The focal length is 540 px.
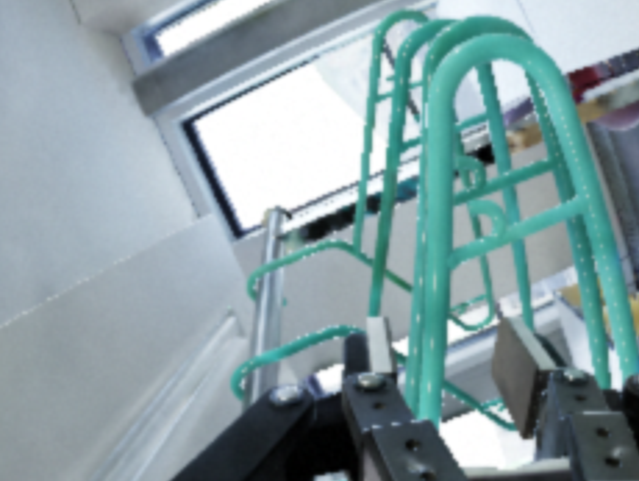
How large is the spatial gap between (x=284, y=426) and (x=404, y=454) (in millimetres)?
27

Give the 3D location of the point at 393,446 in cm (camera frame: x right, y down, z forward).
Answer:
(1.3, 3.5, 8.7)

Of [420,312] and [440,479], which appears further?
[420,312]

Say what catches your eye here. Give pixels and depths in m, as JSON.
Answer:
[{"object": "green hanger", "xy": [573, 154], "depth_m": 0.154}]

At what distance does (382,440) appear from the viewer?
8.9cm

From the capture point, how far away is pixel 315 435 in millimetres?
109

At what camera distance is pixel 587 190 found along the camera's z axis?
0.156m

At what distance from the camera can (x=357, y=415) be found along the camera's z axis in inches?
4.10

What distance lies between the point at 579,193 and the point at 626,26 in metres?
1.276

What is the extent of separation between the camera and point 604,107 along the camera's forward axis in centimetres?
51.2

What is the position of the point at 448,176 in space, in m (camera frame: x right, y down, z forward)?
(0.039, -0.019, 0.158)

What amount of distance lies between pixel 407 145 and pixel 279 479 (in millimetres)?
205

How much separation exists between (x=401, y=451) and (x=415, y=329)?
13.1 cm

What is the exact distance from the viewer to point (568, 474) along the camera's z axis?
0.084 meters

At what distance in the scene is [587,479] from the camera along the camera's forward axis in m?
0.074

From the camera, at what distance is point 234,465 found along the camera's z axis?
0.293ft
